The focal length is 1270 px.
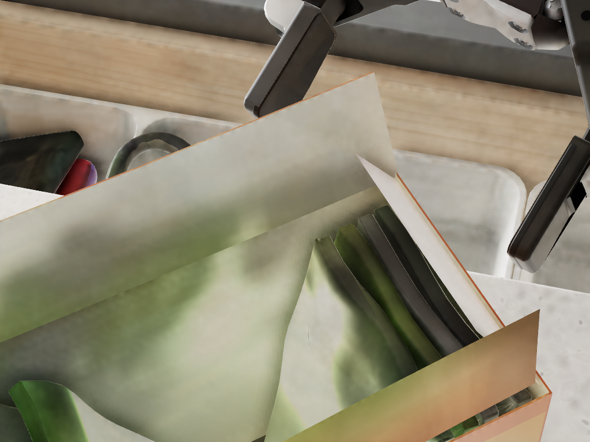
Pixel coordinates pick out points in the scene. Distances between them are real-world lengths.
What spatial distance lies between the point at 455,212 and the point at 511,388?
353mm

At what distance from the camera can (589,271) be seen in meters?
0.610

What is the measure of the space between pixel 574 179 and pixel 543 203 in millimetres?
11

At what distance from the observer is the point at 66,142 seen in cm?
64.0

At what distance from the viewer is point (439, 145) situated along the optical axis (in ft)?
1.955

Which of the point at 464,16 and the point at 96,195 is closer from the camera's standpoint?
the point at 96,195

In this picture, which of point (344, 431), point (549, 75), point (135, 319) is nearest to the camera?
point (344, 431)

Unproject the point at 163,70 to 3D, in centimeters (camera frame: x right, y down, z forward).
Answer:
(-6.3, -7.2, 60.4)

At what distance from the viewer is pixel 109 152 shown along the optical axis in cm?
65.1

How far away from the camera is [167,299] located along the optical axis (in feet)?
1.022

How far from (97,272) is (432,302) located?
79mm

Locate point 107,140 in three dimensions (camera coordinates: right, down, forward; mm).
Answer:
(-95, -41, 645)

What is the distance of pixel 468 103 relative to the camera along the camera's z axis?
0.567 m

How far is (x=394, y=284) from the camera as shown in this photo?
0.305 meters

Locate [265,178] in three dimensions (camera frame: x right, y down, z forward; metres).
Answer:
(-0.007, -0.010, 0.297)

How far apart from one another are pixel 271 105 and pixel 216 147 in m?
0.104

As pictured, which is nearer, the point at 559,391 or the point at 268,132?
the point at 268,132

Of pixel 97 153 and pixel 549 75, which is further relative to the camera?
pixel 97 153

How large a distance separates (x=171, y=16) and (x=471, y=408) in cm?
36.0

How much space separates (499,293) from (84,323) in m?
0.166

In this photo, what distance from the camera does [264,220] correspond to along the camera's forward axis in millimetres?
305

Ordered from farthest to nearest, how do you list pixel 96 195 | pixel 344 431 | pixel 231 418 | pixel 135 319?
1. pixel 231 418
2. pixel 135 319
3. pixel 96 195
4. pixel 344 431

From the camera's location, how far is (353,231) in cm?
31.6
